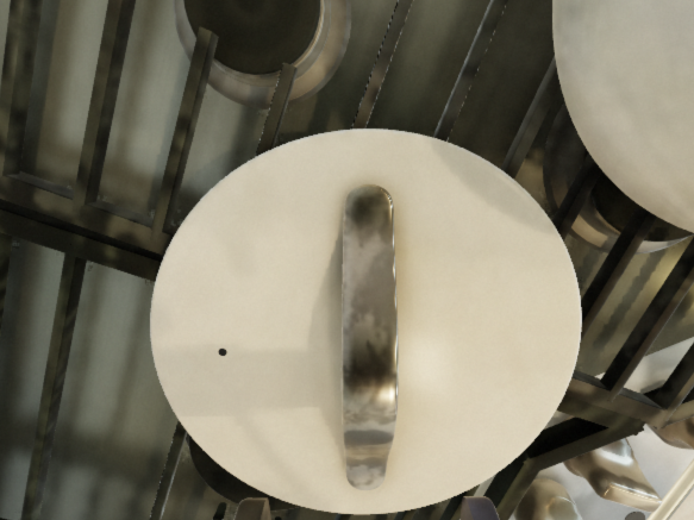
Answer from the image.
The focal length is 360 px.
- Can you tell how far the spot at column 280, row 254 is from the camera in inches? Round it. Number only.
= 6
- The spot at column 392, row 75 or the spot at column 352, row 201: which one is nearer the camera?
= spot at column 352, row 201
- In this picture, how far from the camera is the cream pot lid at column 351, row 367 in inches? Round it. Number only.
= 6
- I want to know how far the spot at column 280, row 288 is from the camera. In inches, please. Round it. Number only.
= 6
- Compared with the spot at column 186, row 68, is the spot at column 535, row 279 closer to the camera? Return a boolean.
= True
